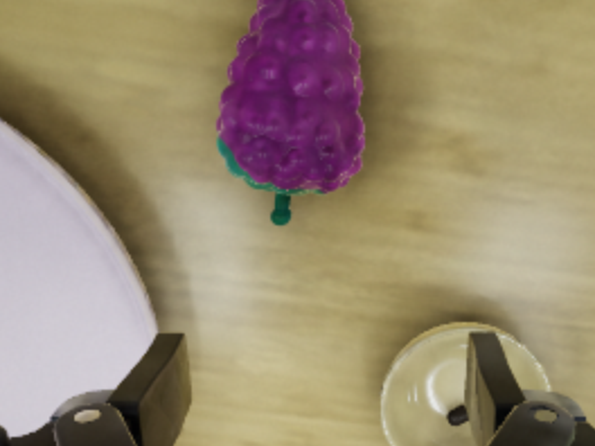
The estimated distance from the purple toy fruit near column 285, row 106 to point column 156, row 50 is 3 inches.
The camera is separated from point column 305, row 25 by 7 inches.
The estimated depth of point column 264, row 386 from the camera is 10 inches.
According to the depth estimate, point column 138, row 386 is 5 inches from the camera.
